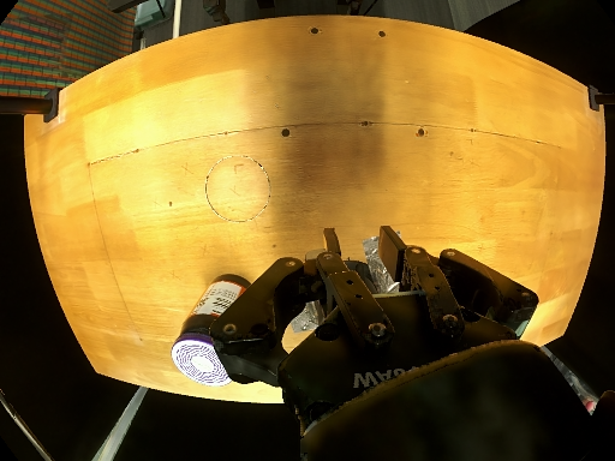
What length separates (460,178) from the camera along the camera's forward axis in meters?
0.282

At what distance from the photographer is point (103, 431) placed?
352mm

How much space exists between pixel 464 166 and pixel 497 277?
0.240 metres

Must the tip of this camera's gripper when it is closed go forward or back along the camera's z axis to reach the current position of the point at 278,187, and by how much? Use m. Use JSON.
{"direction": "forward", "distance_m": 0.116}

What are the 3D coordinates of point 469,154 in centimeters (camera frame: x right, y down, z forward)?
(20.8, -9.8, 27.3)

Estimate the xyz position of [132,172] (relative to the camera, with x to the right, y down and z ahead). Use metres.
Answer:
(-0.231, -0.077, 0.276)

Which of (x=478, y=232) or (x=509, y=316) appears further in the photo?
(x=478, y=232)

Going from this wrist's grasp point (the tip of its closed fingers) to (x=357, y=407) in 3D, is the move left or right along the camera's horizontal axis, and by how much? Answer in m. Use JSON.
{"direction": "left", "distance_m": 0.024}

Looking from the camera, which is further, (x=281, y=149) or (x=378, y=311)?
(x=281, y=149)

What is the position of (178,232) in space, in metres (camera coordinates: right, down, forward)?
(-0.166, 0.002, 0.300)

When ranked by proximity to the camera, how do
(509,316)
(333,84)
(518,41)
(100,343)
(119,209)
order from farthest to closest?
(518,41)
(100,343)
(119,209)
(333,84)
(509,316)

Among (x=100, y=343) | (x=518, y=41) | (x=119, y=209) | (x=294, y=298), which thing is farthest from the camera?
(x=518, y=41)

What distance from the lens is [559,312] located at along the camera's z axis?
0.360 metres

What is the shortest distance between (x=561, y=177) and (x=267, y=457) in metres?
0.885

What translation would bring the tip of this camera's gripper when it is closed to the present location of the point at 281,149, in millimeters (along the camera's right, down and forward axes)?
(-62, -96, 103)

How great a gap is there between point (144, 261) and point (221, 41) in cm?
30.9

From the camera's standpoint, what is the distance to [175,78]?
0.801 ft

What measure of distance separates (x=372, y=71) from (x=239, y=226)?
242 mm

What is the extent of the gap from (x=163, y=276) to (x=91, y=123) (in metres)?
0.256

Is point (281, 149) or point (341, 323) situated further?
point (281, 149)

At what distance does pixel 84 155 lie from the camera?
26.5 centimetres

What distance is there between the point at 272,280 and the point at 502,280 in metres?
0.105

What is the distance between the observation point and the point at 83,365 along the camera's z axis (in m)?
0.381

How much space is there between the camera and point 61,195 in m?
0.280

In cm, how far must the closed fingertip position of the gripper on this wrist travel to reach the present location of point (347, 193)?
12.8

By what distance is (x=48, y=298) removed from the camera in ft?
1.166

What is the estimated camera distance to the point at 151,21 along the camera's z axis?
80.1cm
